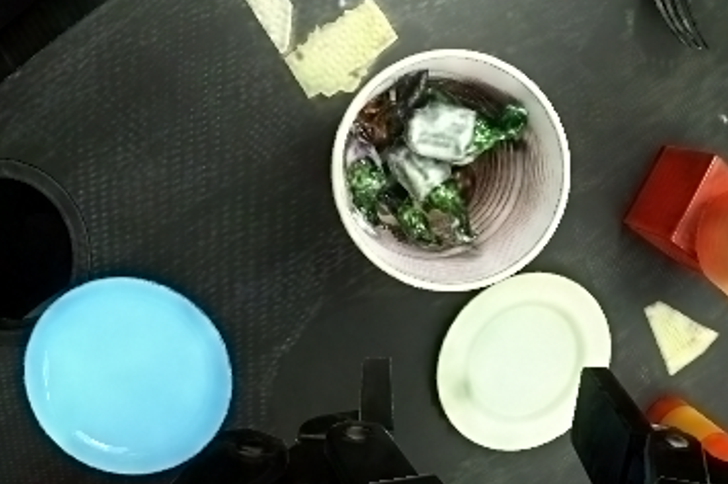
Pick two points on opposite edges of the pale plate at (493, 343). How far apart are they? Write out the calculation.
Physical size ≈ 9.6 cm
Edges: (470, 440), (569, 280)
Size in the image = sqrt((569 - 470)^2 + (440 - 280)^2) = 188 px
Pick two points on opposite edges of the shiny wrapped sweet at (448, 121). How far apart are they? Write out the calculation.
Physical size ≈ 3.8 cm
Edges: (396, 101), (499, 141)
Size in the image = sqrt((499 - 396)^2 + (141 - 101)^2) = 110 px
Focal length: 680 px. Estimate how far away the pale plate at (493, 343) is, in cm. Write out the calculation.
Depth = focal length * physical size / size in the image = 680 * 9.6 / 188 = 34.7 cm
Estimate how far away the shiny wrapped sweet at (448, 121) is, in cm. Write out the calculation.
Depth = focal length * physical size / size in the image = 680 * 3.8 / 110 = 23.5 cm
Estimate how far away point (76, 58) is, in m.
0.261
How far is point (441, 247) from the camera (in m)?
0.246
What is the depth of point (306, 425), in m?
0.136
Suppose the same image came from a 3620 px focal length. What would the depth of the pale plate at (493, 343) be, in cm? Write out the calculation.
Depth = focal length * physical size / size in the image = 3620 * 9.6 / 188 = 184.9 cm
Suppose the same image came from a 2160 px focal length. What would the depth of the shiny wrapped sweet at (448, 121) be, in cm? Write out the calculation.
Depth = focal length * physical size / size in the image = 2160 * 3.8 / 110 = 74.6 cm
